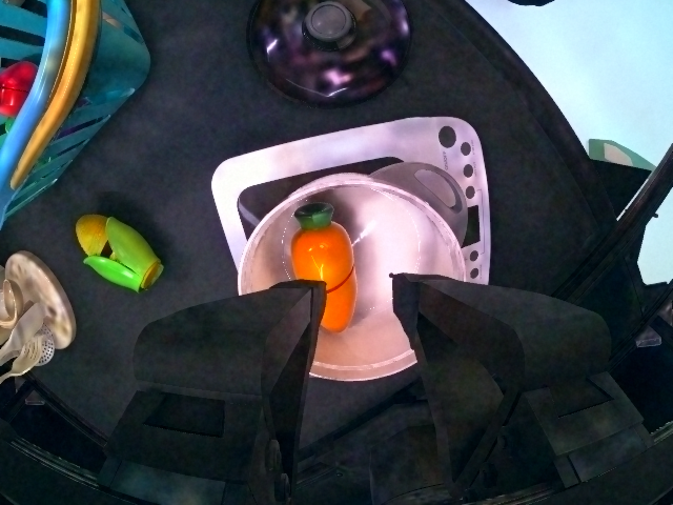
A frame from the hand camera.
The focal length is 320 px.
Identify whichever of the toy turner seen at [17, 340] and the light blue basket seen at [84, 49] lies farther from the camera.
1. the toy turner
2. the light blue basket
Answer: 1.
what depth is the toy ladle seen at [16, 312] at
1. 5.6 centimetres
2. 21.5 centimetres
3. 42.2 centimetres
4. 11.0 centimetres
Answer: 2.
In three-dimensional space, how far apart are the orange carrot seen at [345, 305] and the spot at pixel [460, 64]?
1. 11.4 centimetres
2. 18.5 centimetres
3. 30.1 centimetres
4. 49.1 centimetres
Answer: 2.
Which is nearer in depth, the spot at pixel [67, 241] or the spot at pixel [460, 64]?
1. the spot at pixel [460, 64]
2. the spot at pixel [67, 241]
Answer: 1.
Find the distance between the orange carrot seen at [345, 305] and the camera.
1. 12.1 centimetres
2. 18.4 centimetres
Answer: 2.
Quick one: depth of the spot at pixel [56, 343]?
1. 100.3 centimetres
2. 54.0 centimetres
3. 29.1 centimetres
Answer: 3.
